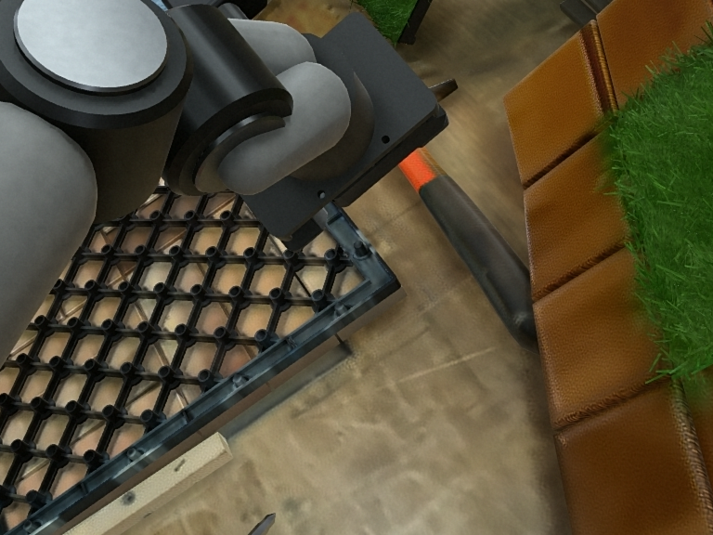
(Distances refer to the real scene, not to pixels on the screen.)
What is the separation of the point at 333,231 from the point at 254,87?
0.300 metres

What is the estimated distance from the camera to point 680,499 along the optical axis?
40.6 cm

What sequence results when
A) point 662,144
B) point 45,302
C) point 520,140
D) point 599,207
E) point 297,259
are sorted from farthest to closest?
point 45,302, point 297,259, point 520,140, point 599,207, point 662,144

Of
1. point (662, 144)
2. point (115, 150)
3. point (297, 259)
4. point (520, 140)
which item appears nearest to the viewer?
point (115, 150)

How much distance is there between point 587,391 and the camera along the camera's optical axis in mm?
466

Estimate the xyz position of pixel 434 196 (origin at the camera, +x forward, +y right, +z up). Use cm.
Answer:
(59.9, 5.0, 4.6)

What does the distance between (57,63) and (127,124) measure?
2.6 cm

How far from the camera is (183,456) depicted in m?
0.572

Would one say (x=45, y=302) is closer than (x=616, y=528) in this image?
No

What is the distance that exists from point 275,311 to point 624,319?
232 millimetres

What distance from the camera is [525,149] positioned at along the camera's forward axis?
562 mm

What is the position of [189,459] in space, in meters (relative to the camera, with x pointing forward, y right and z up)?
(0.569, -0.103, -0.118)

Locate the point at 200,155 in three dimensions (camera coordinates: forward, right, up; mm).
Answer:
(333, -56, 40)

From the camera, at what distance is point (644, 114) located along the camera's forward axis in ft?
1.610

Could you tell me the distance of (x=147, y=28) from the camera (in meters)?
0.287

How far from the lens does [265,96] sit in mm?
332

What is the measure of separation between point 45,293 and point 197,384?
1.128 ft

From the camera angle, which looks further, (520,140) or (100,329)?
(100,329)

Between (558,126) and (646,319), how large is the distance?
144 mm

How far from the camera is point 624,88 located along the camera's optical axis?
50.5 centimetres

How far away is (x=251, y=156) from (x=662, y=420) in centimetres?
22.6

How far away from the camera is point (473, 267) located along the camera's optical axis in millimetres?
561

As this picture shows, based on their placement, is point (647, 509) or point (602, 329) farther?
point (602, 329)
